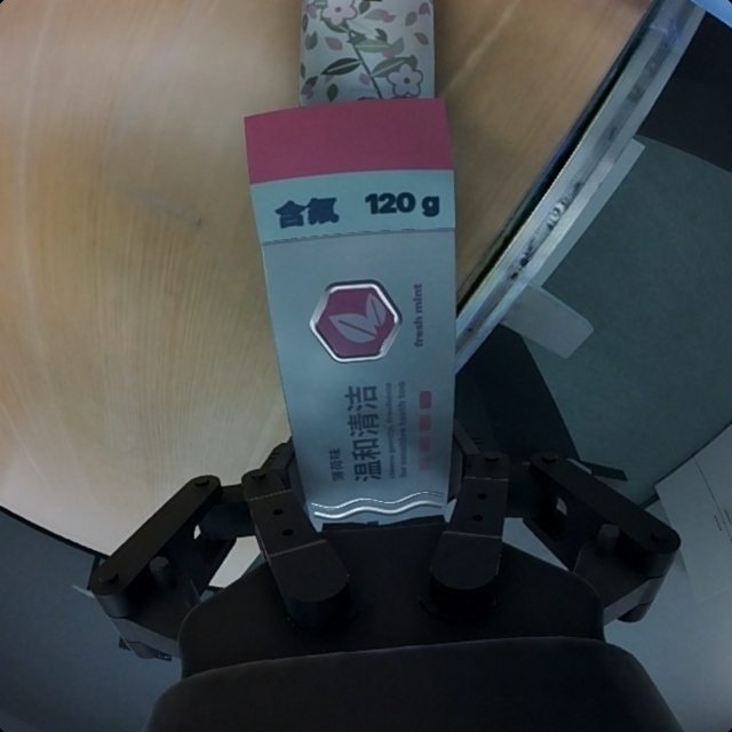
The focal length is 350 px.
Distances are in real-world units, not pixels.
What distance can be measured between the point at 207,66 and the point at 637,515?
0.20 m

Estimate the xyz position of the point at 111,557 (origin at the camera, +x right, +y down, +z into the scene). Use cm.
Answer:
(-6.2, 4.6, 6.1)

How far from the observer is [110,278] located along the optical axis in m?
0.15

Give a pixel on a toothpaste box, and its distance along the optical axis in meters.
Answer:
(344, 166), 0.086 meters

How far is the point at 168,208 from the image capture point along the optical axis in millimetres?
133

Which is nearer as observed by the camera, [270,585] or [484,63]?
[270,585]

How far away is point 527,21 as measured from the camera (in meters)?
0.08

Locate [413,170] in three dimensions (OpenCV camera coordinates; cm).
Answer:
(1.3, -5.3, 8.7)

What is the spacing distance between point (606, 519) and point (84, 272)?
0.25 meters

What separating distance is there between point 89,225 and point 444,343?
178mm

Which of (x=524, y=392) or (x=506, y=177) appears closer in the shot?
(x=506, y=177)

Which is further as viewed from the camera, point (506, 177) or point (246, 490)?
point (506, 177)

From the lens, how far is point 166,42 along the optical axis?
8.2 centimetres

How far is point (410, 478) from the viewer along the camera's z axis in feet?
0.42

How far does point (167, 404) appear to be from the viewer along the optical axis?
0.22 m

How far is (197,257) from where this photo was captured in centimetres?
15.2

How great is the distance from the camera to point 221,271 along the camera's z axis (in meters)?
0.16

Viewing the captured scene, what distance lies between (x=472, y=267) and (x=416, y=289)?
0.242 ft
